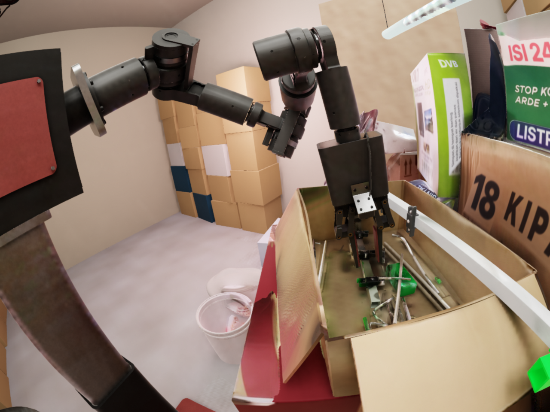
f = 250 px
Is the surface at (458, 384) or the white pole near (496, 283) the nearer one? Closer: the surface at (458, 384)
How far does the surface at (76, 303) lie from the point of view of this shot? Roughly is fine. That's 32 cm.
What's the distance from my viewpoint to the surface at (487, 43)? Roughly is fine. It's 26 cm away.
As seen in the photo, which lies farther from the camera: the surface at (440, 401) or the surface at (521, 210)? The surface at (521, 210) is the more distant one.
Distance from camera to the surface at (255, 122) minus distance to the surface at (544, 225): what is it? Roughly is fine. Roughly 40 cm farther from the camera.
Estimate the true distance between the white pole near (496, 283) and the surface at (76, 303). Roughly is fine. I get 61 cm.
